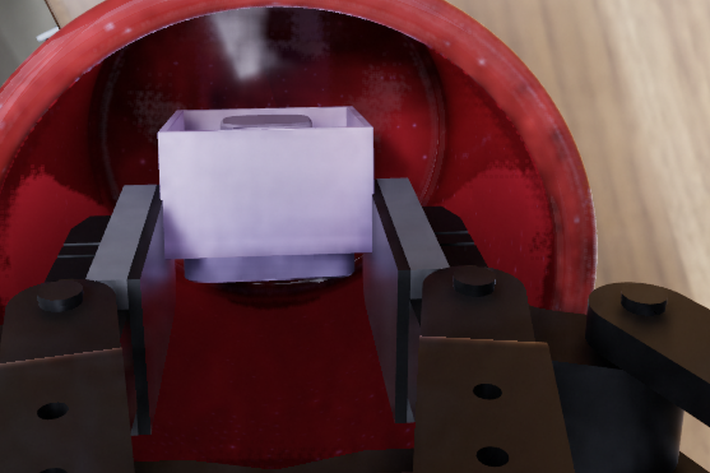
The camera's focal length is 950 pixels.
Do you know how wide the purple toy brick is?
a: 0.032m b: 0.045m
a: 0.032m
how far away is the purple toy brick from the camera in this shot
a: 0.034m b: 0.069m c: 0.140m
c: 0.140m
